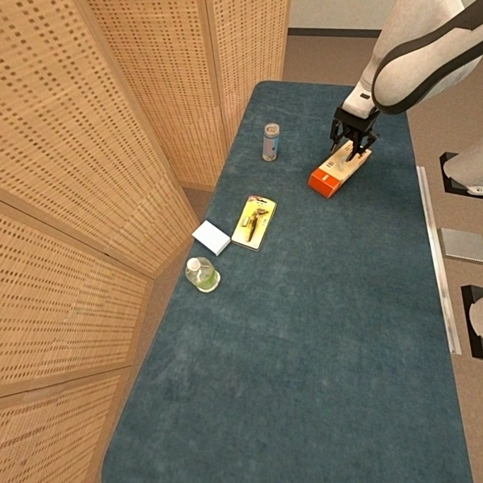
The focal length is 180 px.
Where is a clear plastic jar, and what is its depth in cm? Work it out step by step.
Location: (272, 149)
Edge pixels: (268, 160), (271, 135)
Apparent size = √((271 − 268)² + (160 − 135)²) = 25 px
Real size ≈ 9.7 cm
Depth = focal length × real size / apparent size = 180 × 9.7 / 25 = 69.8 cm
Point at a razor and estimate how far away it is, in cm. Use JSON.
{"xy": [247, 228], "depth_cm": 59.7}
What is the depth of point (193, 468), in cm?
37.4
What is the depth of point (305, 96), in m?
0.896
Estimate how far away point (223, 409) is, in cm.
41.0
